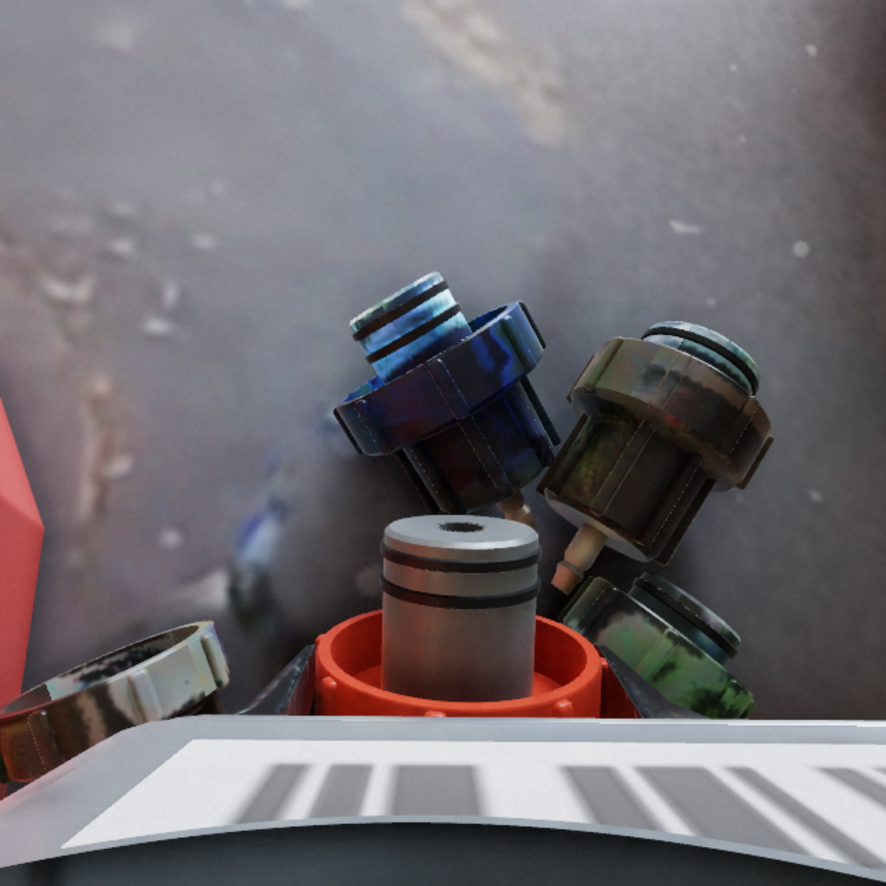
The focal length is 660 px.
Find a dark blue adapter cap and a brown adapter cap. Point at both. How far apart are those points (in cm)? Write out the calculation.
Dark blue adapter cap: pixel (487, 427), depth ≈ 17.2 cm
Brown adapter cap: pixel (687, 377), depth ≈ 17.4 cm
Difference across the image ≈ 5.4 cm
Depth difference = 17.4 − 17.2 = 0.2 cm
Straight-line distance = √(difference across the image² + depth difference²) = √(5.4² + 0.2²) = 5.4 cm
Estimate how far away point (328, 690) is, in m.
0.124
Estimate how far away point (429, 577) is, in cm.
12.8
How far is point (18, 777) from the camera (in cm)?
13.2
